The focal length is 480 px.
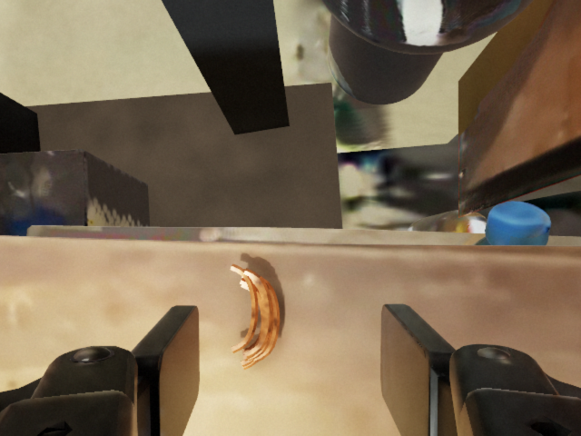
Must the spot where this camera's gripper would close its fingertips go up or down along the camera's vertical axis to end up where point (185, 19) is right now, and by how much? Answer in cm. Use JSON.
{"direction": "up", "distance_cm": 25.0}

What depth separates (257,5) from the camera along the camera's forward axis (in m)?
0.522

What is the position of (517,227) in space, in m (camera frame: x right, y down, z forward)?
(0.198, 0.008, 0.417)

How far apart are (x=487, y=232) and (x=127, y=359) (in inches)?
16.82

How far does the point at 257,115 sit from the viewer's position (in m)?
0.879

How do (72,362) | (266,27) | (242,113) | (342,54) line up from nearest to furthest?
(72,362) → (266,27) → (242,113) → (342,54)

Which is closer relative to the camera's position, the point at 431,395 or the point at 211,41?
the point at 431,395

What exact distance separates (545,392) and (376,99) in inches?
44.19

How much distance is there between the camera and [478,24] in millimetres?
646

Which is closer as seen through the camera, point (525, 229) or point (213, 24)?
point (525, 229)

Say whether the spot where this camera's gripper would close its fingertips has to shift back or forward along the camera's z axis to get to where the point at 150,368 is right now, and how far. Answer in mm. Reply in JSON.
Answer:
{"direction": "back", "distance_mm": 40}

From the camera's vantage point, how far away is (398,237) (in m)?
0.519

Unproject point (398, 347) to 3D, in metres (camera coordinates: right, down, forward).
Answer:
(0.021, 0.026, 0.095)

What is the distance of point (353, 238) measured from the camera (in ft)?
1.707

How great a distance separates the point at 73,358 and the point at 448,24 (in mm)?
676

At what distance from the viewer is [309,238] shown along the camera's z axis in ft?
1.710

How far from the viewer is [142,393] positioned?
71 millimetres

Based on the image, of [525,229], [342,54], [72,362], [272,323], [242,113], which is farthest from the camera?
[342,54]

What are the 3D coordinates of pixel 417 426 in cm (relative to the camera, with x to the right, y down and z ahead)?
(2.2, 3.6, 8.1)

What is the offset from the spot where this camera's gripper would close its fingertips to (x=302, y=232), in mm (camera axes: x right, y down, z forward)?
(13, -14, 408)

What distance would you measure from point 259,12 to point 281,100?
28.7 centimetres

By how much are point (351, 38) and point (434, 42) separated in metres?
0.267

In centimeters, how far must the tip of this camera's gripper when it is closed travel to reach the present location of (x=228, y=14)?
49.3

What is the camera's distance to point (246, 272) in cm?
18.5

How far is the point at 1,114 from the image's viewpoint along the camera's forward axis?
0.867 m

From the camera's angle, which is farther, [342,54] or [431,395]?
[342,54]

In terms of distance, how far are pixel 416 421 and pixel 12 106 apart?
40.34 inches
